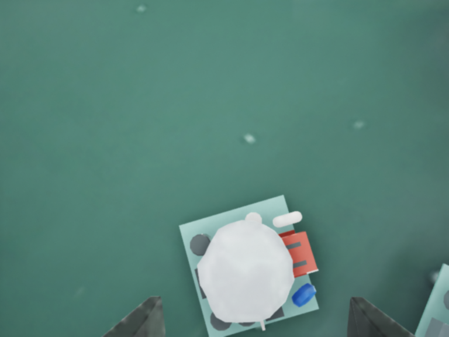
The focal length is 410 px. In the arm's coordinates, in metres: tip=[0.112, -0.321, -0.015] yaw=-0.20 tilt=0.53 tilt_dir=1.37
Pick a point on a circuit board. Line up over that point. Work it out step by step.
Circuit board: at (224, 248)
Going straight down, the gripper lands at: (253, 295)
Error right in the picture: about -0.009 m
Error up in the picture: about 0.015 m
Picture right, in the arm's axes = (cos(yaw), sin(yaw)) = (cos(-0.20), sin(-0.20)) = (0.980, -0.199)
Picture up, in the arm's axes = (-sin(yaw), cos(yaw)) = (0.199, 0.980)
Move = error right * picture right + error up * picture up = -0.009 * (0.980, -0.199) + 0.015 * (0.199, 0.980) = (-0.006, 0.016) m
Target = tip + move = (0.112, -0.321) + (-0.006, 0.016) = (0.106, -0.305) m
Length of the move = sqrt((-0.006)^2 + 0.016^2) = 0.017 m
Lined up before moving (within 0.02 m)? 0.017 < 0.02, so yes
